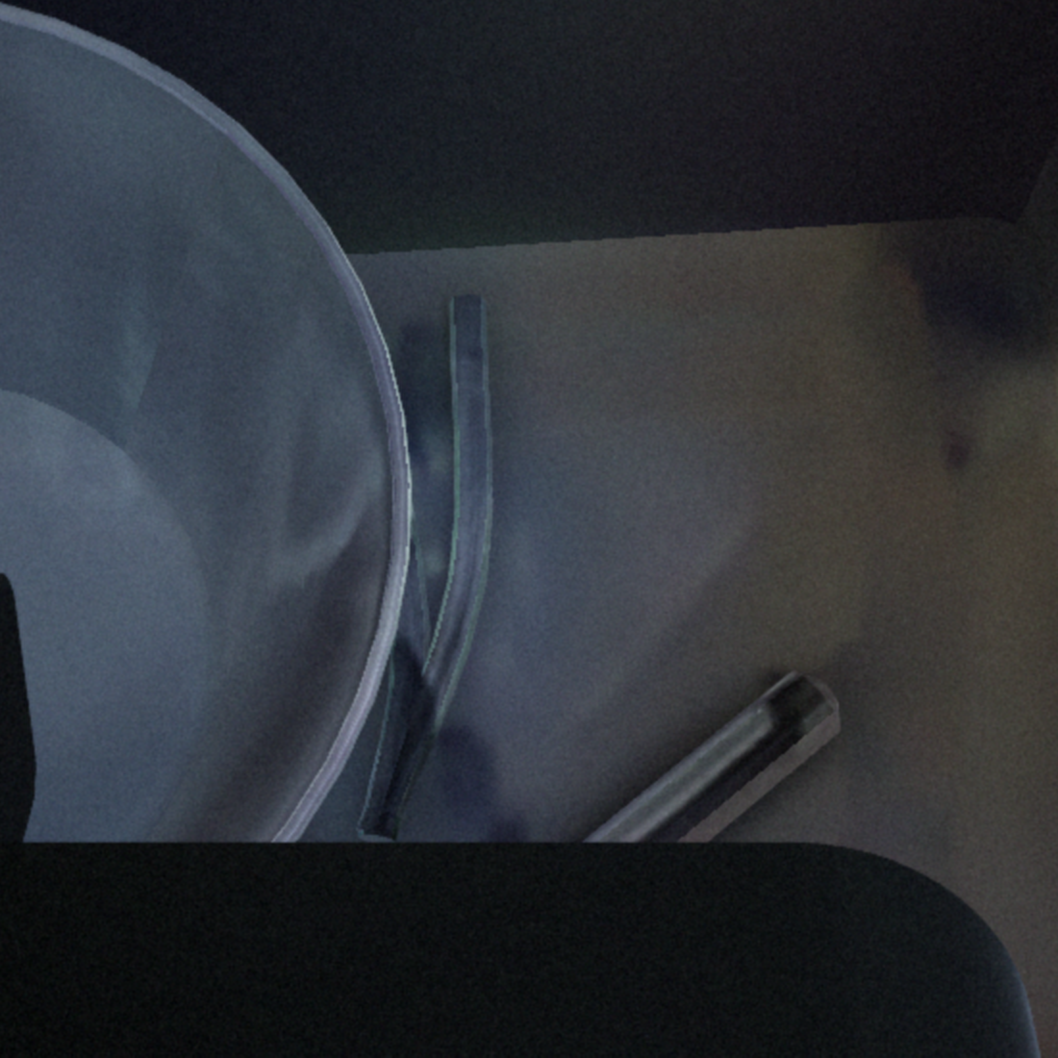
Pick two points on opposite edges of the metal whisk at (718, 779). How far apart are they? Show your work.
Actual size ≈ 2.0 cm
Edges: (694, 750), (744, 811)
Apparent size = sqrt((744 - 694)^2 + (811 - 750)^2) = 79 px
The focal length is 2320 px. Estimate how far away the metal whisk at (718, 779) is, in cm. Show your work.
Distance from the camera = focal length * actual size / apparent size = 2320 * 2.0 / 79 = 58.7 cm
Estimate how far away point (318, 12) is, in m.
0.545
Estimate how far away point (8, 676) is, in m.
0.133
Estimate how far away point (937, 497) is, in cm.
63.0
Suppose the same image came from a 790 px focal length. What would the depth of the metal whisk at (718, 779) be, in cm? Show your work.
Distance from the camera = focal length * actual size / apparent size = 790 * 2.0 / 79 = 20.0 cm
